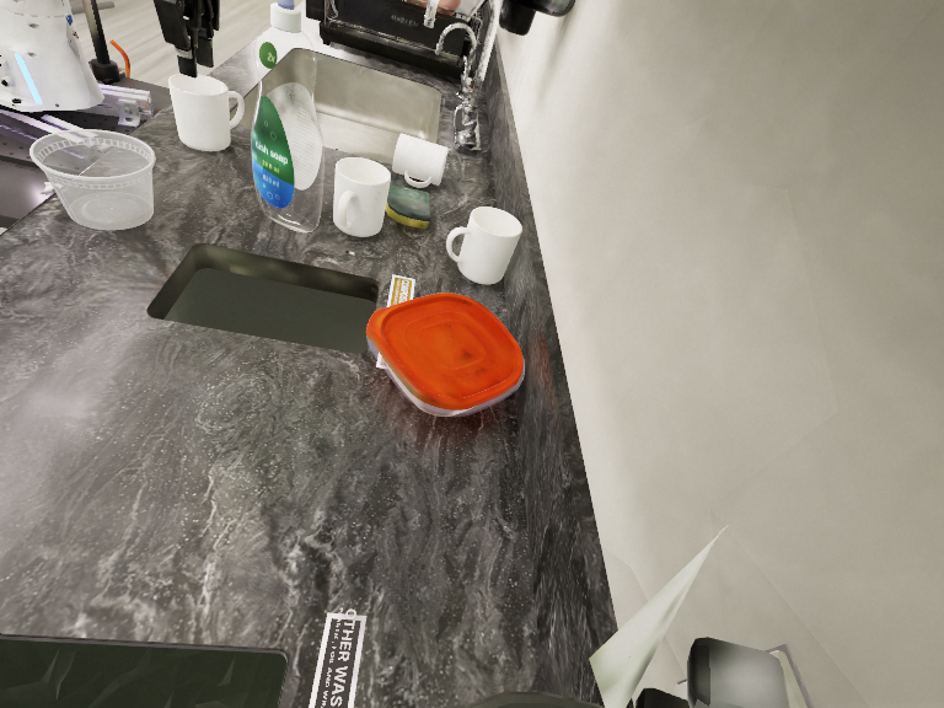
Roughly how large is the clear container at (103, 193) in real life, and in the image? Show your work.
Physical size ≈ 12.7 cm
Edges: (92, 129), (92, 228)
Size in pixels = 228 − 129 = 99 px
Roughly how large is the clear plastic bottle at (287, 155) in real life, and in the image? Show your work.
Physical size ≈ 23.9 cm
Edges: (287, 31), (287, 228)
Size in pixels = 228 − 31 = 197 px
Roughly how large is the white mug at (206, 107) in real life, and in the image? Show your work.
Physical size ≈ 11.5 cm
Edges: (206, 76), (206, 151)
Size in pixels = 151 − 76 = 75 px
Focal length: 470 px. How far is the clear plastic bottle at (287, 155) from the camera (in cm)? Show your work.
Depth = focal length × physical size ÷ size in pixels = 470 × 23.9 ÷ 197 = 57.0 cm
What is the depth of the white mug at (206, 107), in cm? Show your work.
Depth = focal length × physical size ÷ size in pixels = 470 × 11.5 ÷ 75 = 72.1 cm
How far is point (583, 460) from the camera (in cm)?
40.1
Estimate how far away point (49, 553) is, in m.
0.341
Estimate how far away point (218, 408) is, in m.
0.455
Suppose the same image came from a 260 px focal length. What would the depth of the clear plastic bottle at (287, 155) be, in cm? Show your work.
Depth = focal length × physical size ÷ size in pixels = 260 × 23.9 ÷ 197 = 31.5 cm
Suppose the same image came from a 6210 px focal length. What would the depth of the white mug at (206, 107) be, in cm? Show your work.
Depth = focal length × physical size ÷ size in pixels = 6210 × 11.5 ÷ 75 = 952.2 cm
